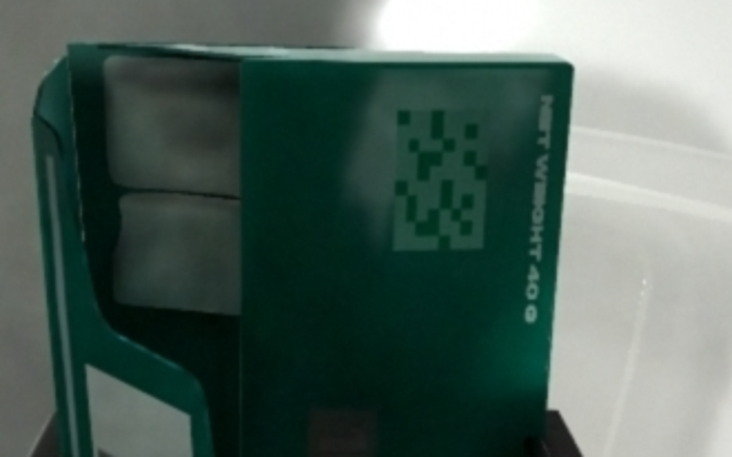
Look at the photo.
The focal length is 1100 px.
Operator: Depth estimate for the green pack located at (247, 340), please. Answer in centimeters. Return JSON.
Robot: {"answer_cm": 11.8}
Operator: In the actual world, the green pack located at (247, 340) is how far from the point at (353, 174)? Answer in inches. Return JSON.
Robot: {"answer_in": 0.8}
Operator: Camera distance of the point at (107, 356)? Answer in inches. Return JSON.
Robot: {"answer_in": 3.9}
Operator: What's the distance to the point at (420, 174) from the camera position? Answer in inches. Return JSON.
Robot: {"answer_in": 4.5}
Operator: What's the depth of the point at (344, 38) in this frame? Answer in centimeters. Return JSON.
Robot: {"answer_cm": 22.3}
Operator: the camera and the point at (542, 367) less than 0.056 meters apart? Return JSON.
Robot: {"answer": false}
